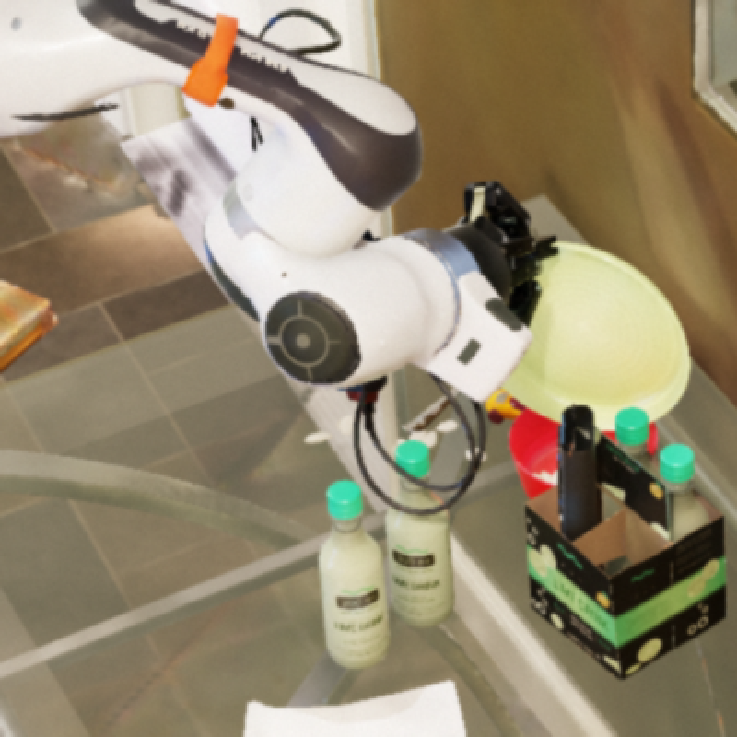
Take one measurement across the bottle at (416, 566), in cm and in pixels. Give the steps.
Physical size ≈ 4.9 cm
Edges: (388, 569), (452, 564)
Size in the image = √((452 - 388)² + (569 - 564)²) = 64 px
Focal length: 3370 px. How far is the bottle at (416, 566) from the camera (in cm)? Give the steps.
Depth = focal length · physical size / size in the image = 3370 · 4.9 / 64 = 258.0 cm
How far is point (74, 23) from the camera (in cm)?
226.0
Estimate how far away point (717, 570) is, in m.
2.572
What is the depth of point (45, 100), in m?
2.268
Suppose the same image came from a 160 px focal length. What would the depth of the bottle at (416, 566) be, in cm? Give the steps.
Depth = focal length · physical size / size in the image = 160 · 4.9 / 64 = 12.2 cm
